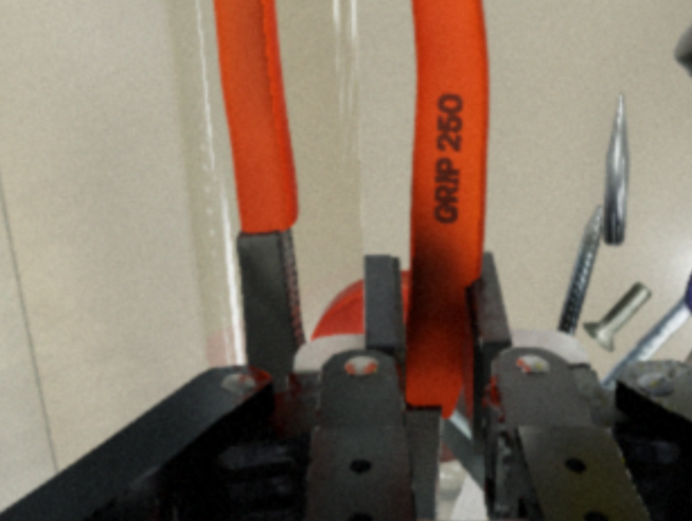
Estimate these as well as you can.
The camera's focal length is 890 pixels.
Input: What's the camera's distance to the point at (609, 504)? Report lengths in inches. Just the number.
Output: 4.1
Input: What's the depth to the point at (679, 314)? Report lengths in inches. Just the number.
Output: 9.0
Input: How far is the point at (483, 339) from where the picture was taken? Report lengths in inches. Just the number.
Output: 5.8
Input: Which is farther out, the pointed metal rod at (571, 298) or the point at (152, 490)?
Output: pointed metal rod at (571, 298)
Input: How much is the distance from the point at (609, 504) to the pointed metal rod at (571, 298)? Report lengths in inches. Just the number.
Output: 5.2
